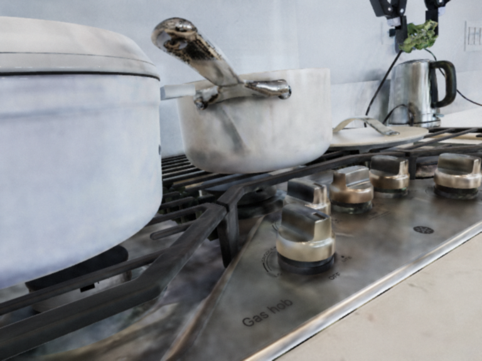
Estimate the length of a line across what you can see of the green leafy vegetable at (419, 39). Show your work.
True size ~ 3.5 cm
Opposite edges: (416, 25), (421, 49)
Size in pixels = sqrt((421 - 416)**2 + (49 - 25)**2) = 25 px
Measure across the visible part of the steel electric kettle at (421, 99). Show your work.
True size ~ 17.6 cm
Opposite edges: (420, 123), (425, 58)
Size in pixels = sqrt((425 - 420)**2 + (123 - 58)**2) = 65 px
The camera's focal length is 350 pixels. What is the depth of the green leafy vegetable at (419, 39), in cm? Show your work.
Depth = focal length * true size / size in pixels = 350 * 3.5 / 25 = 49.0 cm
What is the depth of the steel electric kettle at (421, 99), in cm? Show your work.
Depth = focal length * true size / size in pixels = 350 * 17.6 / 65 = 94.8 cm
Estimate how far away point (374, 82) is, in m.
1.07
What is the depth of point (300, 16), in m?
0.91
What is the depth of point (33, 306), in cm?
26.5
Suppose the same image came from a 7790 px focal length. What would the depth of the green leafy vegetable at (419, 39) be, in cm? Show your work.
Depth = focal length * true size / size in pixels = 7790 * 3.5 / 25 = 1090.6 cm
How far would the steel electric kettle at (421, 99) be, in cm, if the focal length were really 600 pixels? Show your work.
Depth = focal length * true size / size in pixels = 600 * 17.6 / 65 = 162.5 cm
